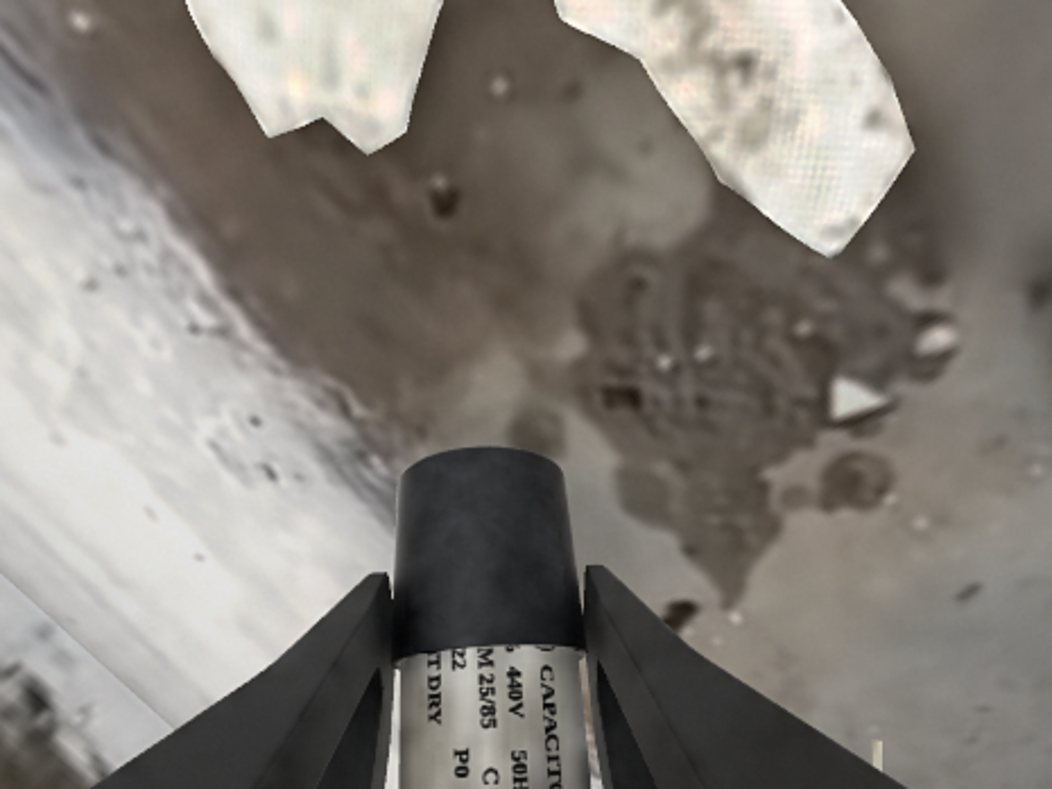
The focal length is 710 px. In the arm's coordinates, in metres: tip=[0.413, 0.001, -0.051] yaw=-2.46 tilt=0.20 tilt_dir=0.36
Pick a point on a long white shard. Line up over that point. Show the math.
Long white shard: at (768, 80)
Spot straight below the gripper: (503, 547)
Offset right in the image ≈ 0.039 m
Offset up in the image ≈ 0.074 m
Image right, in the arm's axes = (cos(yaw), sin(yaw)) = (cos(-2.46), sin(-2.46)) = (-0.777, -0.630)
Image up, in the arm's axes = (-sin(yaw), cos(yaw)) = (0.630, -0.777)
Move = offset right × image right + offset up × image up = 0.039 × (-0.777, -0.630) + 0.074 × (0.630, -0.777) = (0.016, -0.082) m
New position = tip + move = (0.413, 0.001) + (0.016, -0.082) = (0.429, -0.081) m
Distance to move = √(0.016² + (-0.082)²) = 0.084 m
Lined up before moving (within 0.02 m)? 0.084 ≥ 0.02, so no
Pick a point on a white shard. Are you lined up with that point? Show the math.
White shard: at (363, 68)
Spot straight below the gripper: (503, 547)
Offset right in the image ≈ -0.025 m
Offset up in the image ≈ 0.077 m
Image right, in the arm's axes = (cos(yaw), sin(yaw)) = (cos(-2.46), sin(-2.46)) = (-0.777, -0.630)
Image up, in the arm's axes = (-sin(yaw), cos(yaw)) = (0.630, -0.777)
Move = offset right × image right + offset up × image up = -0.025 × (-0.777, -0.630) + 0.077 × (0.630, -0.777) = (0.068, -0.044) m
New position = tip + move = (0.413, 0.001) + (0.068, -0.044) = (0.481, -0.043) m
Distance to move = √(0.068² + (-0.044)²) = 0.081 m
Lined up (within 0.02 m)? 0.081 ≥ 0.02, so no
